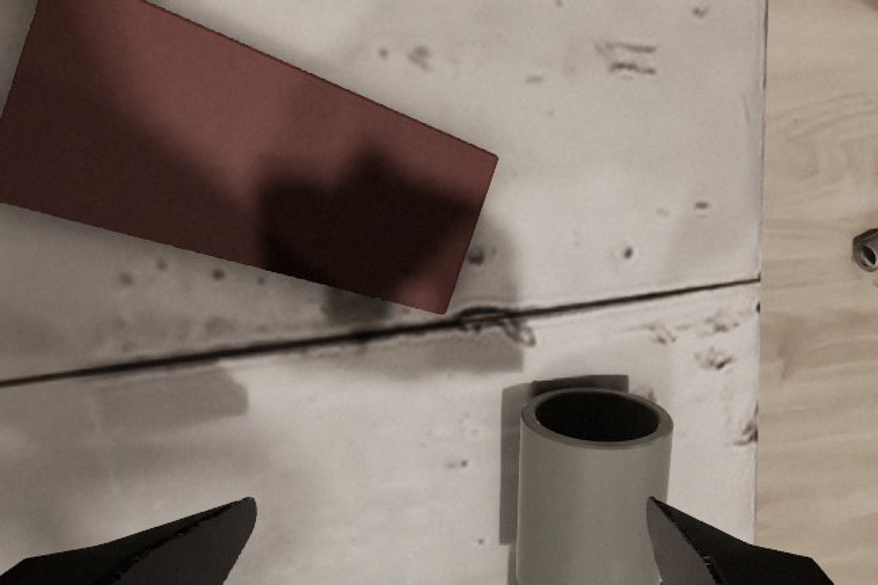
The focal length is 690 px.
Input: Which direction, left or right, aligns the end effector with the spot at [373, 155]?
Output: Left.
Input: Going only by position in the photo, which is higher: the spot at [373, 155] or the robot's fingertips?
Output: The spot at [373, 155].
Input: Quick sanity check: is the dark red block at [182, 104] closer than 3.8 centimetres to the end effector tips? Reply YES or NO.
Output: NO.
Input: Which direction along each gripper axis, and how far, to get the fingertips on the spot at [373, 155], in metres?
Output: 0.018 metres left; 0.058 metres up; 0.032 metres forward.
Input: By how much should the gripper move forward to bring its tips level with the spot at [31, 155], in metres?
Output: 0.013 metres.
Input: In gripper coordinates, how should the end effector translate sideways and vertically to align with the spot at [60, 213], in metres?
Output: 0.069 metres left; 0.047 metres up.
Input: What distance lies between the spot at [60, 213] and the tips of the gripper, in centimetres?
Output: 8.5 centimetres.
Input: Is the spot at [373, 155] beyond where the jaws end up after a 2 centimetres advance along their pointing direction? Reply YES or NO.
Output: YES.
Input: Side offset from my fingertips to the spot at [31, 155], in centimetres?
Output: 7.2 centimetres left.
